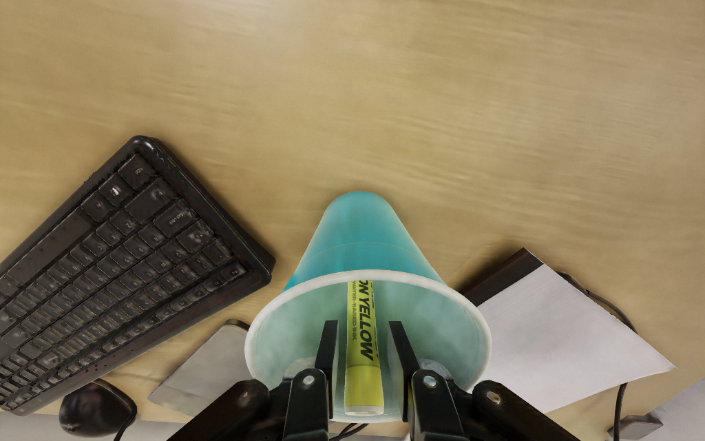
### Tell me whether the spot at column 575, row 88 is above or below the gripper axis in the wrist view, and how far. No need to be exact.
15 centimetres up.

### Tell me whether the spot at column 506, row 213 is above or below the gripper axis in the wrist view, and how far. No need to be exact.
6 centimetres up.

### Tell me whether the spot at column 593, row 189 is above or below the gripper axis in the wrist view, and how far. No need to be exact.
8 centimetres up.

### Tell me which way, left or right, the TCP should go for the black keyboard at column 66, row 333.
Left.

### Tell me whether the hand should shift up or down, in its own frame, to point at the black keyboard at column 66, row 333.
Down.

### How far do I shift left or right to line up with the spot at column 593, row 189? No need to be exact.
19 centimetres right.

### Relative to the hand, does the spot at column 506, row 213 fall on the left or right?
Right.

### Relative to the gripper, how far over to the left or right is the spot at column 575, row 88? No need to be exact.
14 centimetres right.

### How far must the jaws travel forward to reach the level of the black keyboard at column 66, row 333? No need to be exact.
About 9 centimetres.

